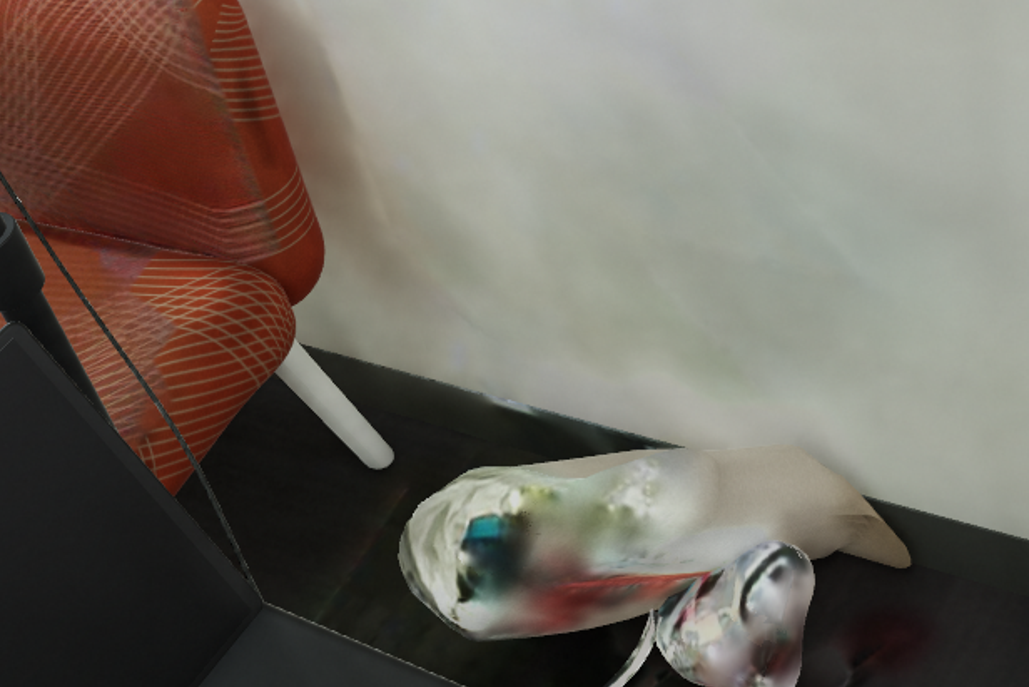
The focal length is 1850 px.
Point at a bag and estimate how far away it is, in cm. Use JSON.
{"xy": [675, 530], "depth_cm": 196.0}
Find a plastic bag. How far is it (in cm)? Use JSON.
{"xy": [737, 619], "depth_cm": 202.9}
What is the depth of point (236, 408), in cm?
214.2
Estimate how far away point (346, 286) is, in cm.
240.8
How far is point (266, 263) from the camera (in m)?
2.153
